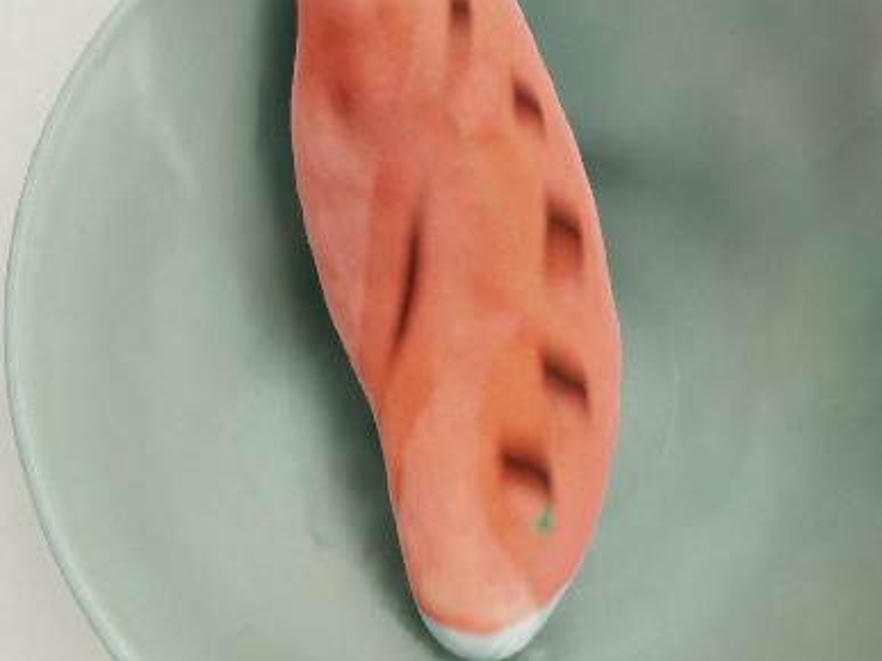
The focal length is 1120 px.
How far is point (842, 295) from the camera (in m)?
0.214
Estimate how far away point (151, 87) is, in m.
0.190
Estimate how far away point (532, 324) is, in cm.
19.4
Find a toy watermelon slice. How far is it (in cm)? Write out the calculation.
Pixel: (516, 495)
Endpoints: (328, 308), (601, 232)
Size in the image = √((601 − 328)² + (308 − 232)²) = 283 px
Physical size ≈ 5.2 cm
Distance from the camera = focal length × physical size / size in the image = 1120 × 5.2 / 283 = 20.6 cm
